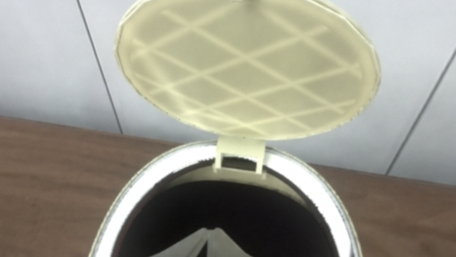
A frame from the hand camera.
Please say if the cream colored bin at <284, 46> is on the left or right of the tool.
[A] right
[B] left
A
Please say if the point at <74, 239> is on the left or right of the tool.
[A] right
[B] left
B
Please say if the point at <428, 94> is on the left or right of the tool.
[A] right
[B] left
A
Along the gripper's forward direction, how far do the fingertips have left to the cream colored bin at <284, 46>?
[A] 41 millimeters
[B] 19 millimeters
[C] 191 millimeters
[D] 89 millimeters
A
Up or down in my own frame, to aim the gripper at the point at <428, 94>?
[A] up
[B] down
B
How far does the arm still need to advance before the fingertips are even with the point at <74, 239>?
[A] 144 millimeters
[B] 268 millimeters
A
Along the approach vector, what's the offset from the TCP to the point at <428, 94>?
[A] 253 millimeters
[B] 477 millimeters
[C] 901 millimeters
A
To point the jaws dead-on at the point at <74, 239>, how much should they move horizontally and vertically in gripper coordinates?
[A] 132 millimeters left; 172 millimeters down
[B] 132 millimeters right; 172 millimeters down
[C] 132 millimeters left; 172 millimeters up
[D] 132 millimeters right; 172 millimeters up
A
